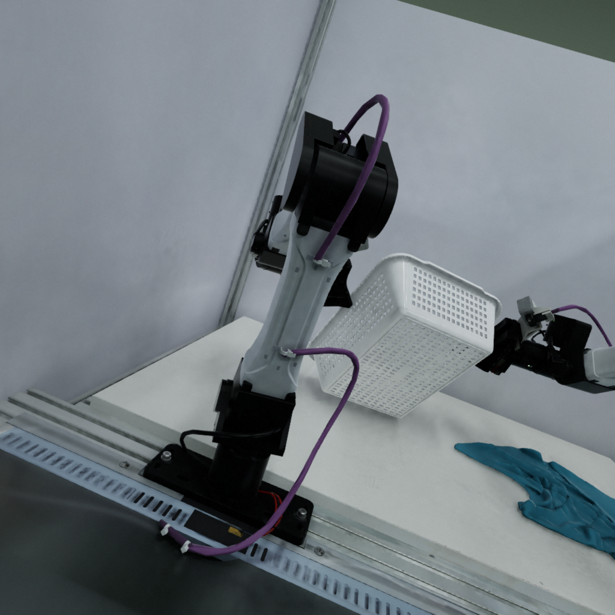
Query: Guess how far the white plastic basket at pixel x=403, y=281 is from the lens. In centimetres, please. No need to be exact. Don't use digits.
Result: Seventy-two centimetres.
Query: Is distance camera to the point at x=90, y=131 smaller than 72 centimetres?
Result: Yes.
Query: Tell me how far into the scene the point at x=429, y=78 sits, measured from the camera. In centimetres, please. No need to be exact. Don't use digits.
Result: One hundred thirteen centimetres.
Query: Could you estimate how far the point at x=69, y=143 is from the camera (centimetres)? No need to be exact. Don't use digits.
Result: Fifty-one centimetres.
Query: depth check: the point at x=302, y=475 beyond the point at x=154, y=610?
Result: Yes.
Query: Depth of the point at x=129, y=540 from the viewer (centimetres)? No need to be exact. Don't use digits.
Result: Forty-one centimetres.
